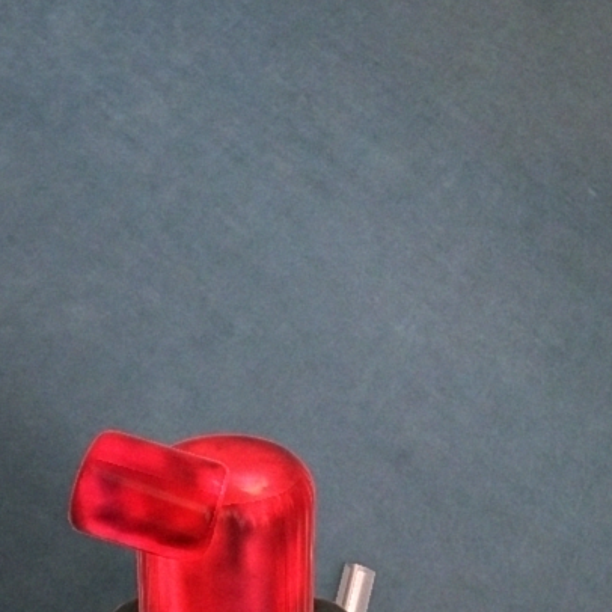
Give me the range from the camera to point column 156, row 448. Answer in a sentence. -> Point column 156, row 448 sits 3.2 inches from the camera.
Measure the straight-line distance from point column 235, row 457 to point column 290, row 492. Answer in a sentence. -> The straight-line distance between point column 235, row 457 and point column 290, row 492 is 0.4 inches.
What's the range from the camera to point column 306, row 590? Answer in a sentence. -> Measured from the camera, point column 306, row 590 is 3.5 inches away.
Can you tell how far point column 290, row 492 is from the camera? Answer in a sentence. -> In this image, the depth of point column 290, row 492 is roughly 3.3 inches.
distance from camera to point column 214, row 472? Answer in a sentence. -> Looking through the camera, point column 214, row 472 is about 3.2 inches away.
